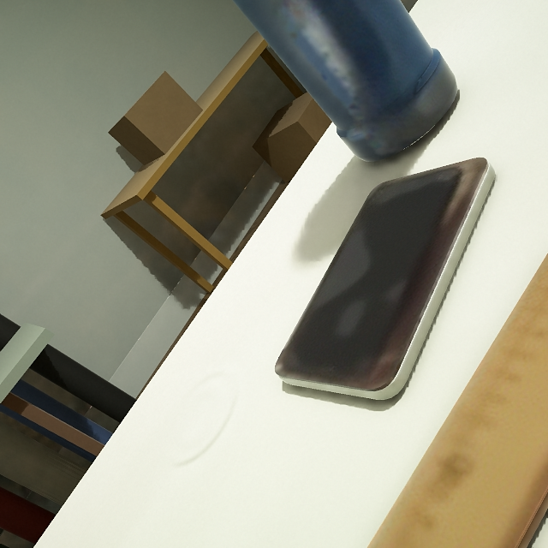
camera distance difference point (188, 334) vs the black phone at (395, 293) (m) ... 0.181
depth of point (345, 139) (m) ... 0.379
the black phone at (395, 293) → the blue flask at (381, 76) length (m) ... 0.168
